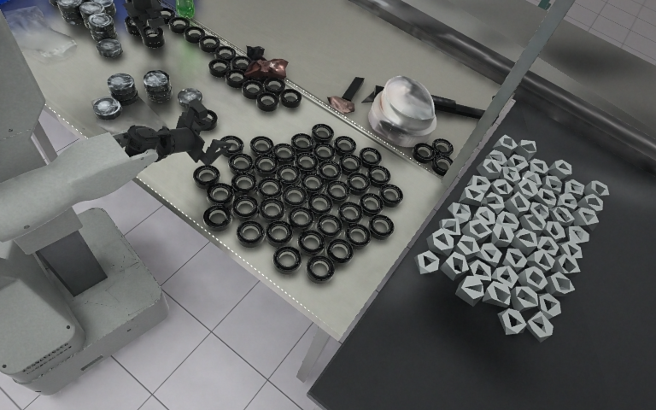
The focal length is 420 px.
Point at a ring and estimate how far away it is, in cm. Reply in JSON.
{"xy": [248, 198], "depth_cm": 116.1}
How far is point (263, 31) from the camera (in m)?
1.619
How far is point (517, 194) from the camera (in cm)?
134.1
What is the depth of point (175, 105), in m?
1.334
